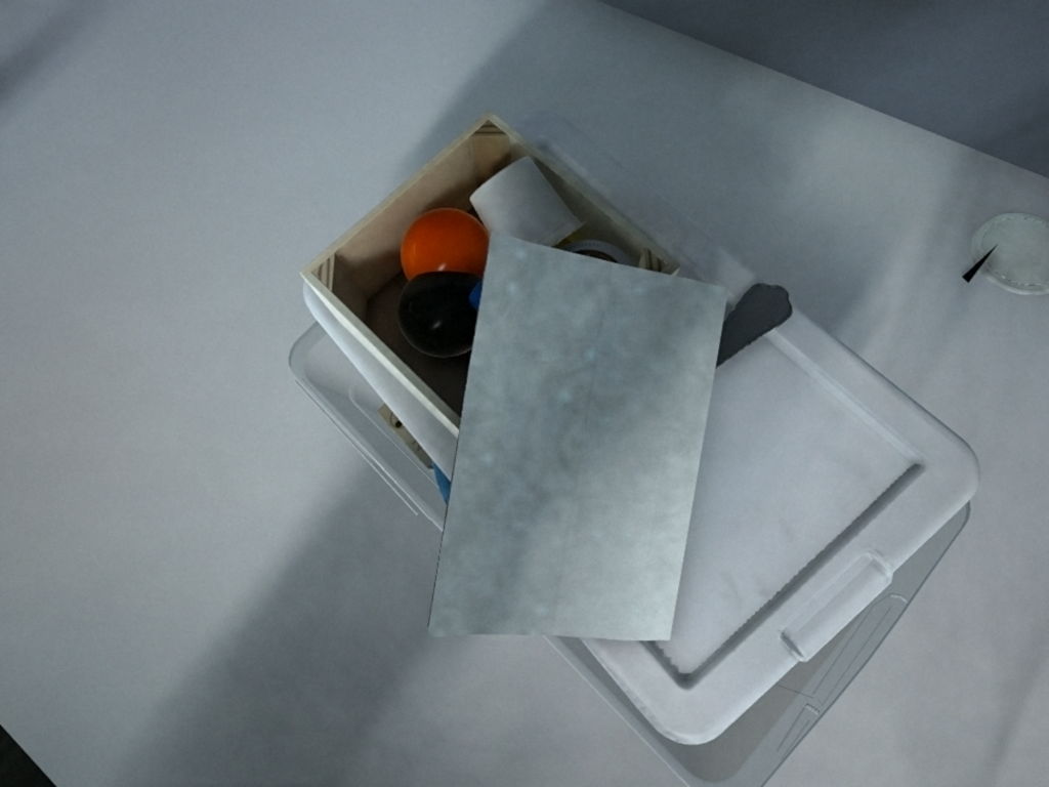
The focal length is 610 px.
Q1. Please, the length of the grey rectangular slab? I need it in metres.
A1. 0.168 m

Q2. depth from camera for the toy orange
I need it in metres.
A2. 0.311 m

